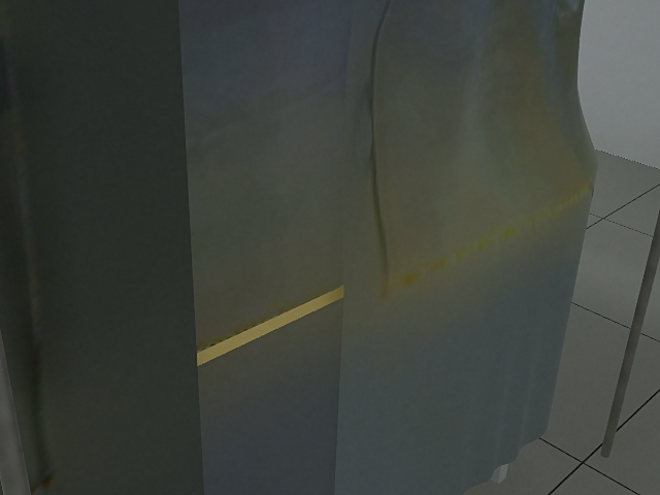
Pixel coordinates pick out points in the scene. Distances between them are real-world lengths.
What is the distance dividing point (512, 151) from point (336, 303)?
412 millimetres

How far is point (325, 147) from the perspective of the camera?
1.052 meters

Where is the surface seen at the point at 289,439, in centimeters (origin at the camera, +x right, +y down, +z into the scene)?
(-5.8, 27.3, 119.7)

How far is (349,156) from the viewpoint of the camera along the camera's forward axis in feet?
3.540

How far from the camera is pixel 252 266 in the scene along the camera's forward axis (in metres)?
1.028

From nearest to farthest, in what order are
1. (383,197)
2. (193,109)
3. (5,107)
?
(5,107) < (193,109) < (383,197)

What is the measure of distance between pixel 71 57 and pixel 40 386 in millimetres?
328

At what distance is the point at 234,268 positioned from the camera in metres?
1.009

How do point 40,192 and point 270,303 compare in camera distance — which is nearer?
point 40,192

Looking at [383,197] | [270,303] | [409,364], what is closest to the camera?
[270,303]

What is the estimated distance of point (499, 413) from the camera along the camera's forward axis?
5.269 ft

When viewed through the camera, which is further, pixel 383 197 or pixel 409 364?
pixel 409 364

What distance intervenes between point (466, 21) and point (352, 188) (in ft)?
0.903

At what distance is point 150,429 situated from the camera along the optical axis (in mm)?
954

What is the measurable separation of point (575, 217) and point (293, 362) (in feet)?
2.193

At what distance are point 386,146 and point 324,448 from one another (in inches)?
18.12

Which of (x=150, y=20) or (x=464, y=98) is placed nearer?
(x=150, y=20)

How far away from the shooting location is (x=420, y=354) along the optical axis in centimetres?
133.6

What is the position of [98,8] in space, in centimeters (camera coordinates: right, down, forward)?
(-19.8, -20.4, 72.1)

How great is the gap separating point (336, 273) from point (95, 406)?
38.9cm

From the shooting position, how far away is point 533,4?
1259mm

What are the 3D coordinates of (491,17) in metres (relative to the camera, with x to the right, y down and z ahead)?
(0.229, -0.326, 1.197)

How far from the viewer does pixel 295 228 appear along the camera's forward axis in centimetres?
105.6
